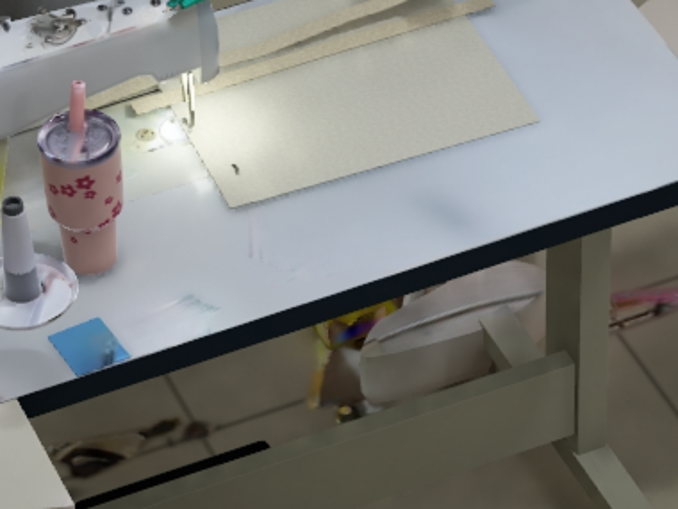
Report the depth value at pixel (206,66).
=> 4.25 m
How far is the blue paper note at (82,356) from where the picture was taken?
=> 4.06 m
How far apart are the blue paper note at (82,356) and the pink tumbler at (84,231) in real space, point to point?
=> 0.15 m
